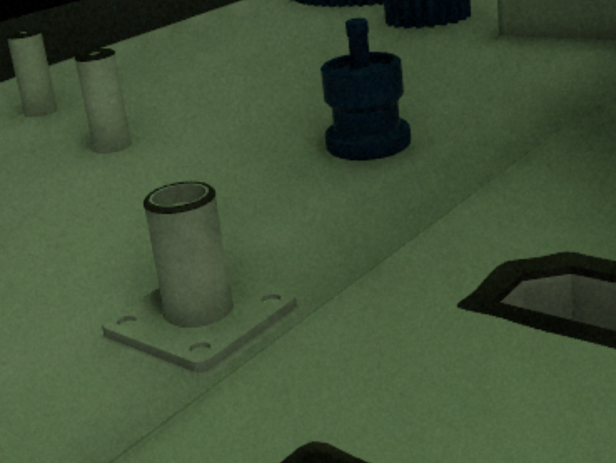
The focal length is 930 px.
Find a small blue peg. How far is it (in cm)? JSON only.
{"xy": [371, 96], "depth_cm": 15.2}
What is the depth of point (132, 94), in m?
0.22
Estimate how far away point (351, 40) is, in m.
0.15
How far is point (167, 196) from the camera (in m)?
0.11
